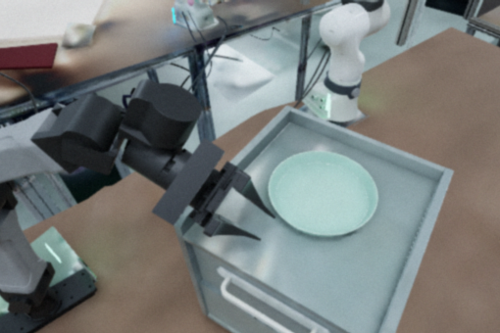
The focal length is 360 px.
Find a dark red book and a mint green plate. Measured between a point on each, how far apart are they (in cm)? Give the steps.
Dark red book: pixel (45, 60), depth ≈ 143.4 cm
Mint green plate: pixel (344, 207), depth ≈ 60.1 cm
Offset in the image plane ≈ 120.2 cm
Depth offset = 143.4 - 60.1 = 83.3 cm
Distance = √(offset in the image plane² + depth offset²) = √(120.2² + 83.3²) = 146.2 cm
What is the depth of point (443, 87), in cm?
147.7
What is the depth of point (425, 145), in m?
1.226
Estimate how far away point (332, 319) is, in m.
0.476
